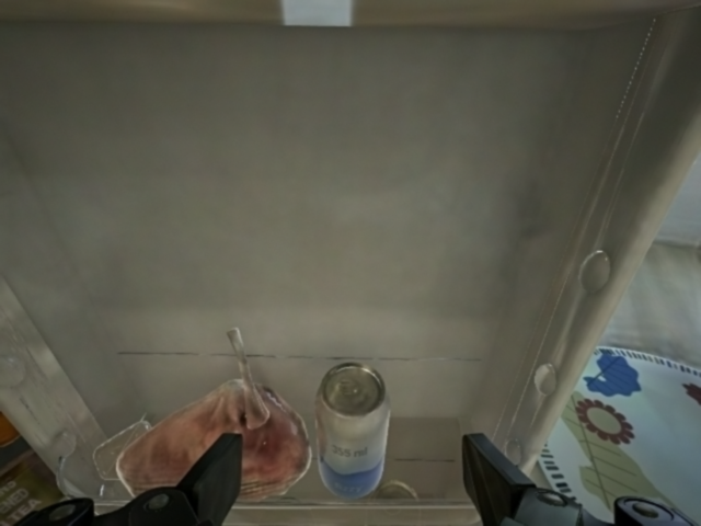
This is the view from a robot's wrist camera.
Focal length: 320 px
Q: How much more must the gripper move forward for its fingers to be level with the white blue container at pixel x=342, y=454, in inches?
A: 5.2 in.
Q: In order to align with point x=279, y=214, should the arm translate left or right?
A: Left.
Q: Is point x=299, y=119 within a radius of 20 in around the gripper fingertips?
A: Yep.
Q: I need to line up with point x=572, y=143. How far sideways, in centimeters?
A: Right: 14.2 cm.
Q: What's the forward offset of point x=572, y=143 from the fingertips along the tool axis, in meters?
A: 0.053 m.
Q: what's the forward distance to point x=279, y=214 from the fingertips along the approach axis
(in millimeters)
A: 104 mm.
